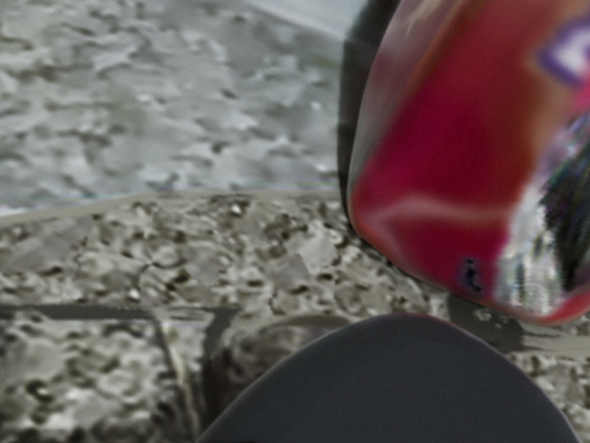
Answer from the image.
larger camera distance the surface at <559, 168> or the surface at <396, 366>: The surface at <559, 168>.
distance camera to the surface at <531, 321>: 45.4 centimetres.
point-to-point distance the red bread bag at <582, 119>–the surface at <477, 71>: 3.3 centimetres.
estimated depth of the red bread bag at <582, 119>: 37.6 centimetres.
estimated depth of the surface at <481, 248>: 42.5 centimetres.
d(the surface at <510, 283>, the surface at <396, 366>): 12.3 centimetres.
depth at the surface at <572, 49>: 36.7 centimetres.
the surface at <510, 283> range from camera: 43.7 centimetres.
